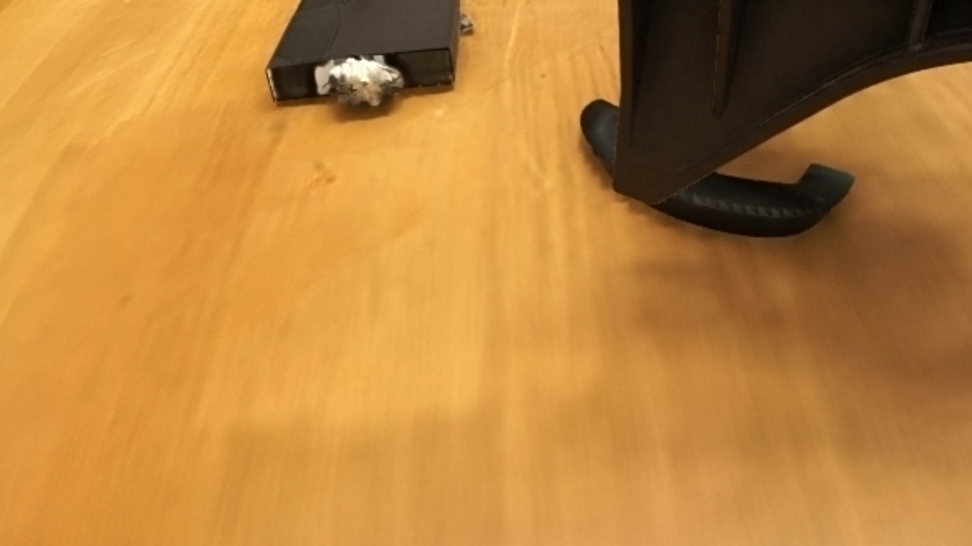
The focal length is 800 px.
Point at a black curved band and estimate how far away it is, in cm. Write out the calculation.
Pixel: (735, 195)
Opposite edges: (661, 212), (845, 196)
Apparent size = sqrt((845 - 661)^2 + (212 - 196)^2) = 185 px
Real size ≈ 5.3 cm
Depth = focal length * real size / apparent size = 800 * 5.3 / 185 = 22.9 cm
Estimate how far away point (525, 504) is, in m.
0.155
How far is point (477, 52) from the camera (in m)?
0.307
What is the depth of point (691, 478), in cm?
16.0
